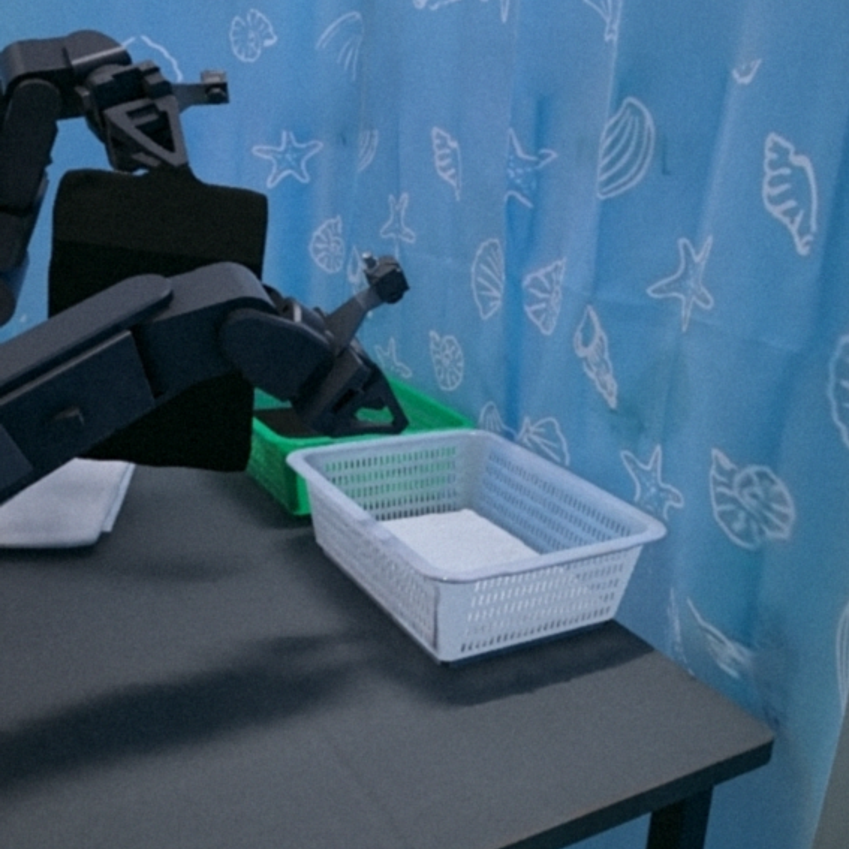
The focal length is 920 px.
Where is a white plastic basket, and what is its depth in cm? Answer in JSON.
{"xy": [445, 595], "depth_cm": 75.4}
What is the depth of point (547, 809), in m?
0.631
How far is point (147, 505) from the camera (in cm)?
108.4
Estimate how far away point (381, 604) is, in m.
0.887
